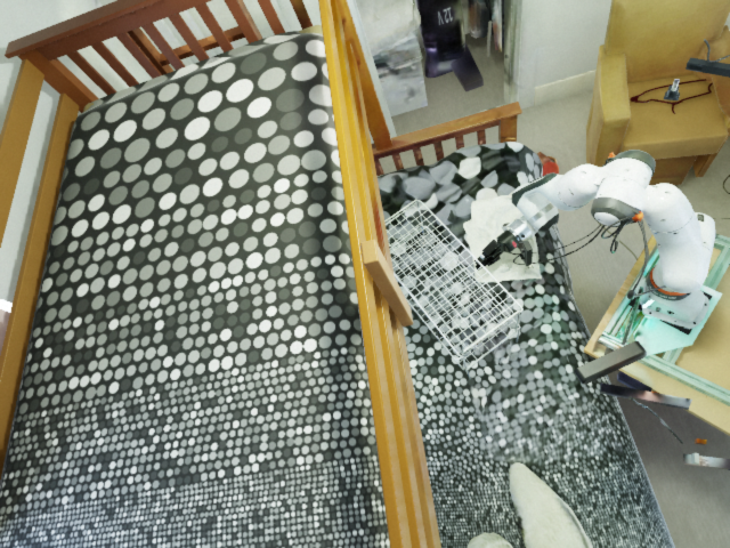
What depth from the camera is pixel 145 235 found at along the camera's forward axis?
1265 mm

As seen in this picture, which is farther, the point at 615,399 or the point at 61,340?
the point at 615,399

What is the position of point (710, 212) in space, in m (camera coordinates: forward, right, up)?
(2.528, 1.869, 0.331)

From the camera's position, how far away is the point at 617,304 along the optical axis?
1.739 metres

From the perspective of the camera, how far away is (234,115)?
1361 mm

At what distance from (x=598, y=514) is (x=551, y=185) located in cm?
104.9

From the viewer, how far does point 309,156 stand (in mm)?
1224

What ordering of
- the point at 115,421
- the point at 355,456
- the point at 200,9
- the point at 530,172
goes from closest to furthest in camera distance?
the point at 355,456 → the point at 115,421 → the point at 200,9 → the point at 530,172

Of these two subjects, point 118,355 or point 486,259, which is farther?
point 486,259

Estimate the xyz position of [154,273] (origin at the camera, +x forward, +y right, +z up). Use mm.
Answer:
(1202, -542, 1)

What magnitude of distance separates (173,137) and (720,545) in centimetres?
264.4

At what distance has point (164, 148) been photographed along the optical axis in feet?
4.552

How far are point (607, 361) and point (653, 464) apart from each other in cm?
138.6

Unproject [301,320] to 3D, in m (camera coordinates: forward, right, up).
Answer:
(1.030, -0.140, -0.102)

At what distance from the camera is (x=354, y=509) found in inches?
33.55

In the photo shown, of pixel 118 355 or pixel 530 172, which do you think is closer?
pixel 118 355

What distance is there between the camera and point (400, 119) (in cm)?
336.7

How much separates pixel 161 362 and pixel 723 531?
2.358m

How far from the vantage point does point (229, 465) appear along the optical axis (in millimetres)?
941

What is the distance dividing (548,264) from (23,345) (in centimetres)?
182.6

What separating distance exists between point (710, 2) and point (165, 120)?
2372 mm

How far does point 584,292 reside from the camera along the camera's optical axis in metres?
2.531

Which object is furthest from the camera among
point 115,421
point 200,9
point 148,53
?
point 148,53
